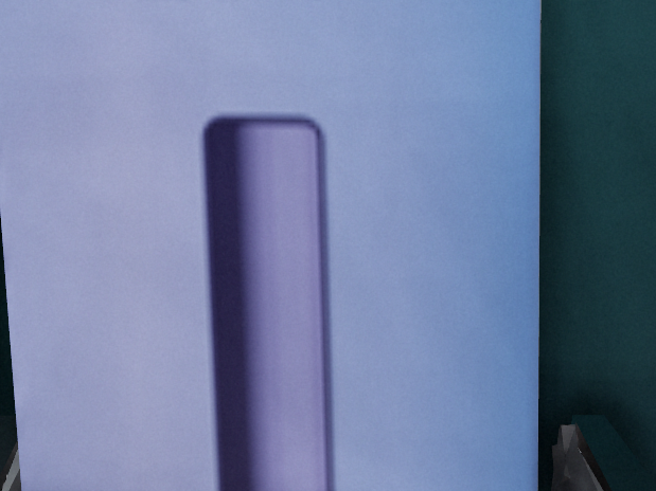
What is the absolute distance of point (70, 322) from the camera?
121 mm

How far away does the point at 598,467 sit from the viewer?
13.8 cm

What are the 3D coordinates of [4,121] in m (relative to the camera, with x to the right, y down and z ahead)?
(-0.036, -0.014, 0.120)

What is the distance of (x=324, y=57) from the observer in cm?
11.1

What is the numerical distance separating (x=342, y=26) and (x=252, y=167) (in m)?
0.017

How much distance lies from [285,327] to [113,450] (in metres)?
0.025

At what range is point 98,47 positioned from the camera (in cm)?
11.7

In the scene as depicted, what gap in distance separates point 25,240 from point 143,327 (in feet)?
0.055

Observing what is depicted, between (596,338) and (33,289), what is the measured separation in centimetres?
8.5

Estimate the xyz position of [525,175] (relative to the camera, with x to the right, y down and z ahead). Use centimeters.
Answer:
(1.9, -0.7, 10.8)

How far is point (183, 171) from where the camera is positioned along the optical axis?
116 millimetres

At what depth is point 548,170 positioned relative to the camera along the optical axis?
164mm

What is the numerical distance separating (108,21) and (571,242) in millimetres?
80

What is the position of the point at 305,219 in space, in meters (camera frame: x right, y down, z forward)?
(-0.002, -0.003, 0.114)

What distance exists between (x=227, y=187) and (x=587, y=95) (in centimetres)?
6.9

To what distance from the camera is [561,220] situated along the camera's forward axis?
0.164 metres

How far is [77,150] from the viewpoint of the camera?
119 millimetres

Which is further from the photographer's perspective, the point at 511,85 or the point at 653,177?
the point at 653,177

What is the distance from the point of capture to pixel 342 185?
0.112 m

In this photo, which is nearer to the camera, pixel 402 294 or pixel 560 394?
pixel 402 294

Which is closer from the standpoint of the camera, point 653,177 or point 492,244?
point 492,244
